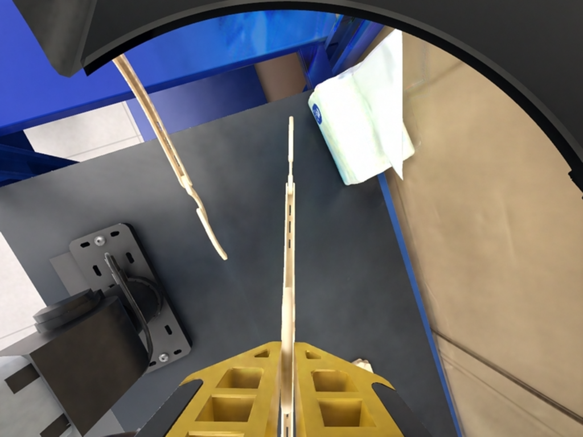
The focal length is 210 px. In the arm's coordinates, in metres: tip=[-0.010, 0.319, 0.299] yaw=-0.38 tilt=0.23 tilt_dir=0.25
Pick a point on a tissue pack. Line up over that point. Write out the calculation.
Tissue pack: at (375, 103)
Where the gripper would land: (260, 242)
Gap right in the image ~ 0.129 m
Gap up in the image ~ 0.176 m
Image right, in the arm's axes = (cos(yaw), sin(yaw)) = (cos(-0.38), sin(-0.38)) = (0.929, -0.371)
Image up, in the arm's axes = (-sin(yaw), cos(yaw)) = (0.371, 0.929)
Move = gap right * image right + gap up * image up = 0.129 * (0.929, -0.371) + 0.176 * (0.371, 0.929) = (0.185, 0.116) m
Target = tip + move = (-0.010, 0.319) + (0.185, 0.116) = (0.175, 0.435) m
Distance to move = sqrt(0.185**2 + 0.116**2) = 0.218 m
Lined up to begin with (within 0.02 m)? 0.218 >= 0.02, so no
